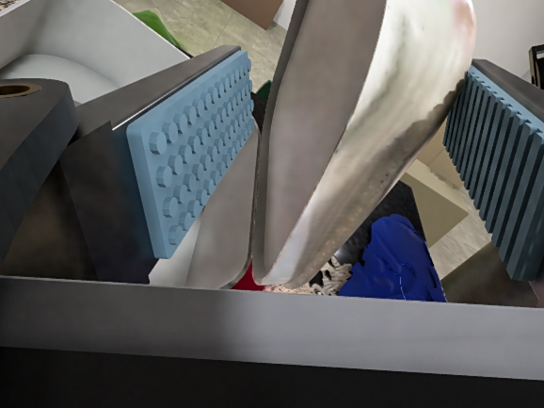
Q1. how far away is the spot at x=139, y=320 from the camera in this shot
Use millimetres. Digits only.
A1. 25

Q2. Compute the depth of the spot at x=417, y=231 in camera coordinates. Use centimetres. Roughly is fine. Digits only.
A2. 38

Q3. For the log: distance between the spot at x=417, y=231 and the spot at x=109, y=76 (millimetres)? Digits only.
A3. 287

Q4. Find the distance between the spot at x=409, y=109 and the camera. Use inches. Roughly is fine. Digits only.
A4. 4

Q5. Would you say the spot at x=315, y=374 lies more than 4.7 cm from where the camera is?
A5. no

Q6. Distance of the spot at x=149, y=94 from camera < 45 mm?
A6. no

